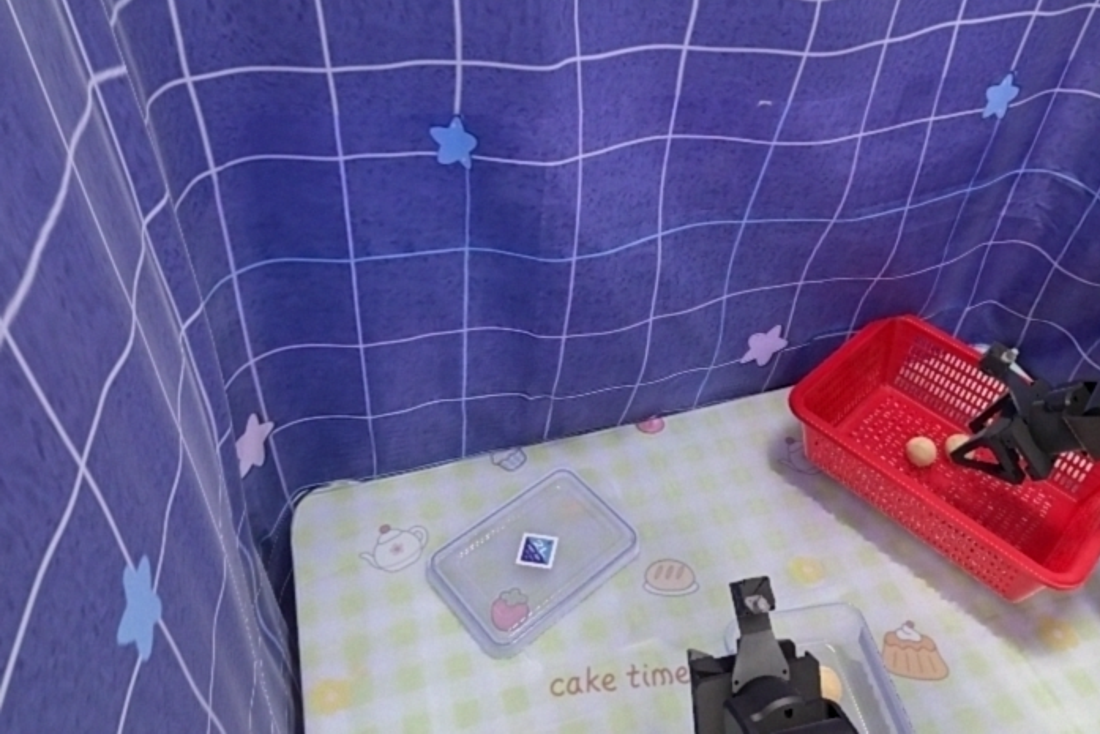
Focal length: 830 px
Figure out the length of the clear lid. 20.8 centimeters
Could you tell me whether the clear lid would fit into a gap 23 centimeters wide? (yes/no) yes
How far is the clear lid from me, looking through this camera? 89.5 centimeters
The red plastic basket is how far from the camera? 107.1 centimeters
